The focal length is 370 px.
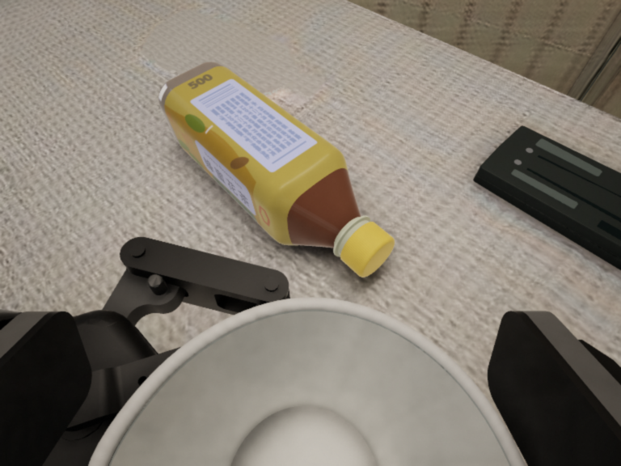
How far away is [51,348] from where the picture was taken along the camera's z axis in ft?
0.219

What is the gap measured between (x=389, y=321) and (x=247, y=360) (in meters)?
0.036

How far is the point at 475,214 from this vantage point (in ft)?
0.864

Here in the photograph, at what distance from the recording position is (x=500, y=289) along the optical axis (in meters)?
0.233

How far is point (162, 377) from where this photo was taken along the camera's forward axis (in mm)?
67

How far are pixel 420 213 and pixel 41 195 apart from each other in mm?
301

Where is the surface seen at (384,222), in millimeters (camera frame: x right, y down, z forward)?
(53, -7, 264)

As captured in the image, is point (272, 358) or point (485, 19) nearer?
point (272, 358)

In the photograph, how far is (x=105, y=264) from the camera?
0.259 metres

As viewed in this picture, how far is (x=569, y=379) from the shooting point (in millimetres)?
54

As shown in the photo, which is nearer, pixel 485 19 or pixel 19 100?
pixel 19 100

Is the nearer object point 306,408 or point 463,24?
point 306,408

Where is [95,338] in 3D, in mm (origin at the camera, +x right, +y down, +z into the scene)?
(-65, 32, 112)

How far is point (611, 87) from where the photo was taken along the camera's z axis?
59.9 centimetres

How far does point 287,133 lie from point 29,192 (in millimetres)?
226

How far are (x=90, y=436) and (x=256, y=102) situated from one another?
0.705 ft

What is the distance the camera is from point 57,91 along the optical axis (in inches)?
14.55
